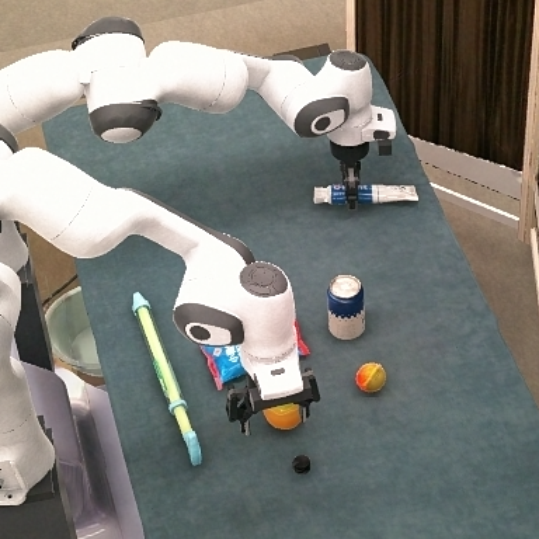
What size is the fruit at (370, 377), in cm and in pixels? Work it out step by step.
True size ~ 5.2 cm
Opposite edges: (356, 377), (386, 377)
Size in pixels = 386 - 356 = 30 px
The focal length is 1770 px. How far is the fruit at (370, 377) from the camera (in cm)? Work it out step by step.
Depth = focal length * true size / size in pixels = 1770 * 5.2 / 30 = 306.8 cm
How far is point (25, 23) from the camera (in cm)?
505.7
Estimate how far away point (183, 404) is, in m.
3.08
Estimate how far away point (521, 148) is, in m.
4.20
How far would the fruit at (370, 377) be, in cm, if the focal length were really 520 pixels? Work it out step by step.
Depth = focal length * true size / size in pixels = 520 * 5.2 / 30 = 90.1 cm
